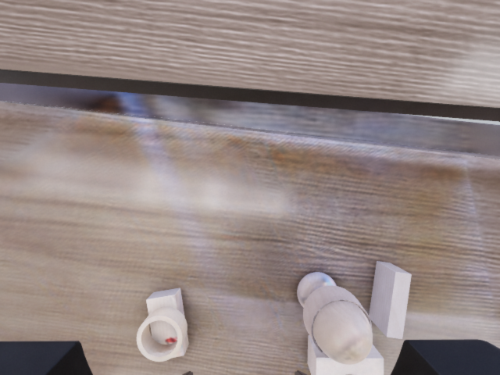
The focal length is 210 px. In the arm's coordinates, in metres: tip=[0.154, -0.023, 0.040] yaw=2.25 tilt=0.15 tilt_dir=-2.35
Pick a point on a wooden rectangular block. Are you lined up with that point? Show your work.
Wooden rectangular block: pixel (173, 298)
Where the gripper would land: (246, 297)
Offset right in the image: about -0.071 m
Offset up in the image: about 0.007 m
Image right, in the arm's axes = (cos(yaw), sin(yaw)) = (cos(2.25), sin(2.25)) = (-0.628, 0.778)
Image up, in the arm's axes = (-sin(yaw), cos(yaw)) = (-0.778, -0.628)
Move = offset right * image right + offset up * image up = -0.071 * (-0.628, 0.778) + 0.007 * (-0.778, -0.628) = (0.039, -0.060) m
Goal = tip + move = (0.154, -0.023) + (0.039, -0.060) = (0.193, -0.083) m
Distance to move = sqrt(0.039^2 + (-0.060)^2) = 0.072 m
Lined up (within 0.02 m)? 0.072 >= 0.02, so no
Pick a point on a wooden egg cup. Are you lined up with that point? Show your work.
Wooden egg cup: pixel (315, 294)
Where the gripper would land: (246, 297)
Offset right in the image: about 0.058 m
Offset up in the image: about 0.027 m
Image right, in the arm's axes = (cos(yaw), sin(yaw)) = (cos(2.25), sin(2.25)) = (-0.628, 0.778)
Image up, in the arm's axes = (-sin(yaw), cos(yaw)) = (-0.778, -0.628)
Move = offset right * image right + offset up * image up = 0.058 * (-0.628, 0.778) + 0.027 * (-0.778, -0.628) = (-0.057, 0.028) m
Goal = tip + move = (0.154, -0.023) + (-0.057, 0.028) = (0.097, 0.005) m
Distance to move = sqrt((-0.057)^2 + 0.028^2) = 0.064 m
Lined up (within 0.02 m)? 0.064 >= 0.02, so no
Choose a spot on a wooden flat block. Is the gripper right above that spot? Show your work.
Wooden flat block: pixel (386, 286)
Where the gripper would land: (246, 297)
Offset right in the image: about 0.134 m
Offset up in the image: about 0.023 m
Image right, in the arm's axes = (cos(yaw), sin(yaw)) = (cos(2.25), sin(2.25)) = (-0.628, 0.778)
Image up, in the arm's axes = (-sin(yaw), cos(yaw)) = (-0.778, -0.628)
Move = offset right * image right + offset up * image up = 0.134 * (-0.628, 0.778) + 0.023 * (-0.778, -0.628) = (-0.102, 0.090) m
Goal = tip + move = (0.154, -0.023) + (-0.102, 0.090) = (0.052, 0.067) m
Distance to move = sqrt((-0.102)^2 + 0.090^2) = 0.136 m
Lined up (within 0.02 m)? 0.136 >= 0.02, so no
